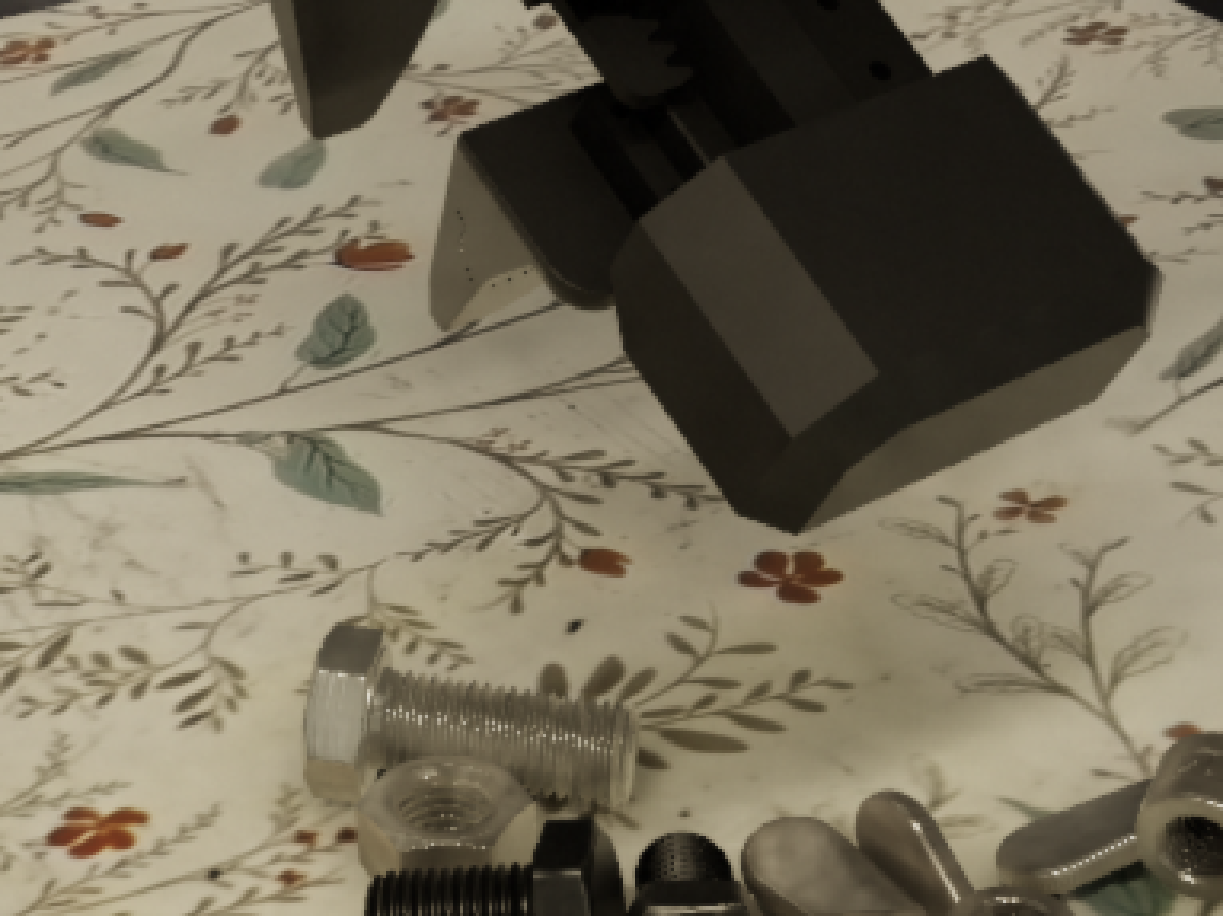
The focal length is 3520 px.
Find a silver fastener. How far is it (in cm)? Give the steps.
Location: (1176, 821)
Edges: (1199, 734), (1199, 899)
Apparent size = 899 - 734 = 165 px
Real size ~ 2.3 cm
Depth = focal length * real size / apparent size = 3520 * 2.3 / 165 = 49.1 cm
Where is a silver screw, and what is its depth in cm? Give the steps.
Location: (579, 748)
Edges: (307, 706), (634, 760)
Apparent size = sqrt((634 - 307)**2 + (760 - 706)**2) = 331 px
Real size ~ 4.9 cm
Depth = focal length * real size / apparent size = 3520 * 4.9 / 331 = 52.1 cm
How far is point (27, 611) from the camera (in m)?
0.595
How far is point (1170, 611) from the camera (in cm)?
56.4
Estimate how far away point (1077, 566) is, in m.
0.579
